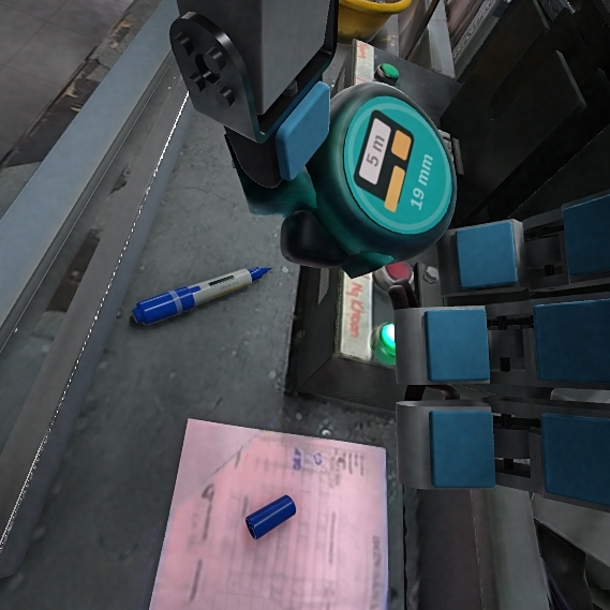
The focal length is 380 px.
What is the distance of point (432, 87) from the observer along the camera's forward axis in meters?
0.504

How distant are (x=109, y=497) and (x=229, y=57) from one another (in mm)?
270

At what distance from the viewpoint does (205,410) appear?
29.3 centimetres

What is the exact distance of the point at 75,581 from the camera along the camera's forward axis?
21.8 cm

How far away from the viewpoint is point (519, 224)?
0.144 metres

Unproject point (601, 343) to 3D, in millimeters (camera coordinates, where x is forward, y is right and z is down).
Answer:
(104, 78, 10)

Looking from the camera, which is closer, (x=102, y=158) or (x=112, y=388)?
(x=112, y=388)

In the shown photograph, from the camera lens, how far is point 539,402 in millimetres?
120

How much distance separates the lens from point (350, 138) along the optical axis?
0.125 metres

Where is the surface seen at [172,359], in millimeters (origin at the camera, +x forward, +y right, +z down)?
(303, -107, 44)

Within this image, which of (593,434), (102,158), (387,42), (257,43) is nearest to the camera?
(257,43)

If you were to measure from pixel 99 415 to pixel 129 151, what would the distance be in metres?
0.271

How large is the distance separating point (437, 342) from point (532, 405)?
0.111 feet

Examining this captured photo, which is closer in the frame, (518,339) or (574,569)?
(518,339)

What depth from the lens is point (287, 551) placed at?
261mm

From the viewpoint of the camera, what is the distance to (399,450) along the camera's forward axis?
0.392 ft

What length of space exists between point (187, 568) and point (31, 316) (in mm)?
214
